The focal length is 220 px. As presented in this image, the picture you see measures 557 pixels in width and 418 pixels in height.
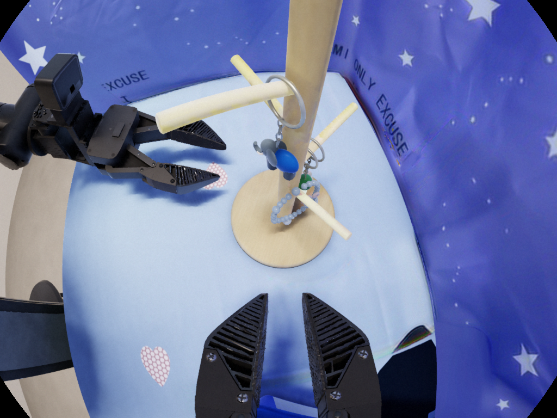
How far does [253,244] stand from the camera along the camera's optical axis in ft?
0.926

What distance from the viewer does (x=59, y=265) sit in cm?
94.1

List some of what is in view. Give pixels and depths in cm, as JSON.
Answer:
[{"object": "blue-grey beaded bracelet", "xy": [287, 220], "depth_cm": 24.1}, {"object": "elephant charm keychain", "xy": [268, 146], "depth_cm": 13.5}]

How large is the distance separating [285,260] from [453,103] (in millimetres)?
281

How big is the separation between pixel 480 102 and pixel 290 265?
11.19 inches

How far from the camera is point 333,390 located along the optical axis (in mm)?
68

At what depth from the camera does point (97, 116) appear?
0.203 metres

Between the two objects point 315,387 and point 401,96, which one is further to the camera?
point 401,96

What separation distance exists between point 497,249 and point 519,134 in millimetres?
107

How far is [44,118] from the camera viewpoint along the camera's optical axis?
0.145 m

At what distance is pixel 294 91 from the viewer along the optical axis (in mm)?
86

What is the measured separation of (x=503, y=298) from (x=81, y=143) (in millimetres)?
486

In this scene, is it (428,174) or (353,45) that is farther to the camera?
(353,45)

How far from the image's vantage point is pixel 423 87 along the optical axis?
0.724 feet

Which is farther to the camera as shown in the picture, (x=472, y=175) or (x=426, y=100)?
(x=426, y=100)

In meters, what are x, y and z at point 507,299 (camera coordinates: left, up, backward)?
(-0.217, -0.086, -0.119)

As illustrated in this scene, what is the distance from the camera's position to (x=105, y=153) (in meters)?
0.195

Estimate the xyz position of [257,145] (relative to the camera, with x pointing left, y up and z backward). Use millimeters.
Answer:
(15, 44, -150)
